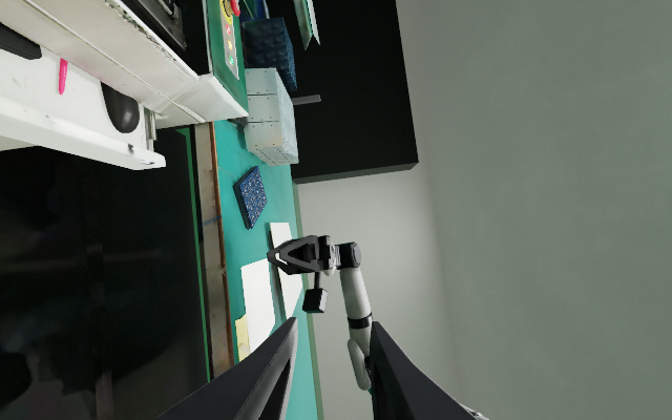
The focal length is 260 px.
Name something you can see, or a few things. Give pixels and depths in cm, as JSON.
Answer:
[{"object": "white sheet", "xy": [260, 284], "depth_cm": 84.0}, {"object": "black mouse", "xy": [122, 104], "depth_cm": 49.0}, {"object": "dark blue block", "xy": [267, 50], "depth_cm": 93.0}, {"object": "blue circuit board panel", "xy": [255, 205], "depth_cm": 83.1}]

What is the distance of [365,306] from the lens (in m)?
0.641

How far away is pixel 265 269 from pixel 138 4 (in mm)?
718

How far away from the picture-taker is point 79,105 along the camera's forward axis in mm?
437

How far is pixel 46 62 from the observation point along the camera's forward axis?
1.296 feet

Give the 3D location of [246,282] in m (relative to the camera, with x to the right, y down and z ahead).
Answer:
(-0.247, 0.201, 0.729)

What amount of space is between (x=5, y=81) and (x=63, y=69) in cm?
8.4

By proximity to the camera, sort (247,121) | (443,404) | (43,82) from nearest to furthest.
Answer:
(443,404) → (43,82) → (247,121)

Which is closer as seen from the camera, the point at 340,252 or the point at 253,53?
the point at 340,252

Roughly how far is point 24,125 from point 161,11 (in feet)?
0.824

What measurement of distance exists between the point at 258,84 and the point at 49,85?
0.505 meters

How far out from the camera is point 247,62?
0.944 metres

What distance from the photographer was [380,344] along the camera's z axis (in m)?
0.083

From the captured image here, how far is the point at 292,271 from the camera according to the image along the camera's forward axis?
1.637 ft

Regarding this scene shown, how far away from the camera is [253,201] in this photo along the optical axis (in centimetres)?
81.6

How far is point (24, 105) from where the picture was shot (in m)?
0.337

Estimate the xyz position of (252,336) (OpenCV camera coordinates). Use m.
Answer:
(-0.229, 0.347, 0.727)

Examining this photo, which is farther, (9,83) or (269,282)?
(269,282)
